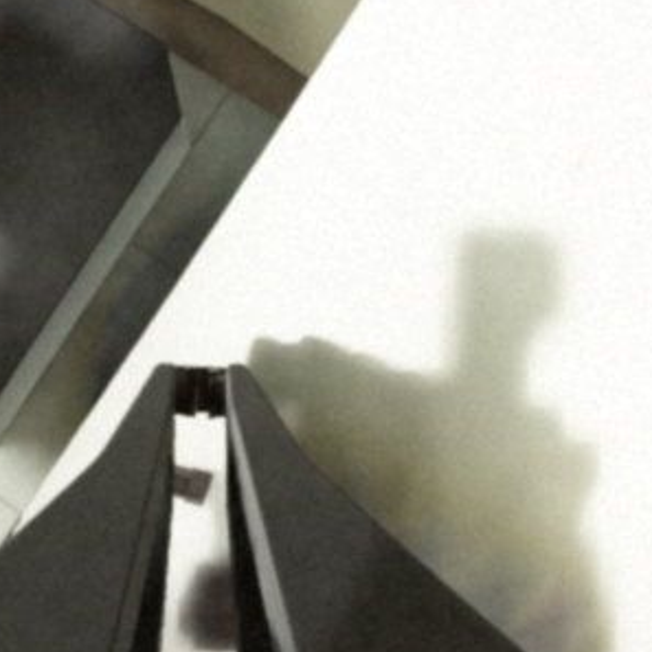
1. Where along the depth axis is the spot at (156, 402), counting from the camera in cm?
9.0 cm
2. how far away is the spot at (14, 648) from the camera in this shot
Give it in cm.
4.2 cm
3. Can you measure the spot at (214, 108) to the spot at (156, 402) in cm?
84.0 cm
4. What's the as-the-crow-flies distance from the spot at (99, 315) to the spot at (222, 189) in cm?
25.3 cm
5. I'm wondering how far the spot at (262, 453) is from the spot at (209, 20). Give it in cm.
55.3 cm
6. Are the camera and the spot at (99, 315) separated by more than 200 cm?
No
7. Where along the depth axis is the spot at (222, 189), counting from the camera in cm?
87.0 cm
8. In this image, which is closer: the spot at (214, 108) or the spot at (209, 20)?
The spot at (209, 20)
